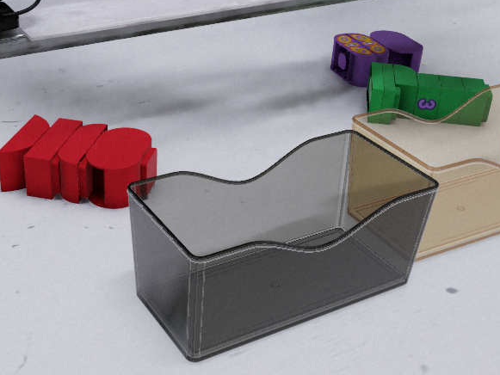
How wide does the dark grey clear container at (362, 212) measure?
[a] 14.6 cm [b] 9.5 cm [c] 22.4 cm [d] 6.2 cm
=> b
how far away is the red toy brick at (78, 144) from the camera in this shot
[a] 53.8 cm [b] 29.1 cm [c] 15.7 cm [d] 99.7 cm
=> a
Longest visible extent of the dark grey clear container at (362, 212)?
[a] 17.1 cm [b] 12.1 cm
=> a
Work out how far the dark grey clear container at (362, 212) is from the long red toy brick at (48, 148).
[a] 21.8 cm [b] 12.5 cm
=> a
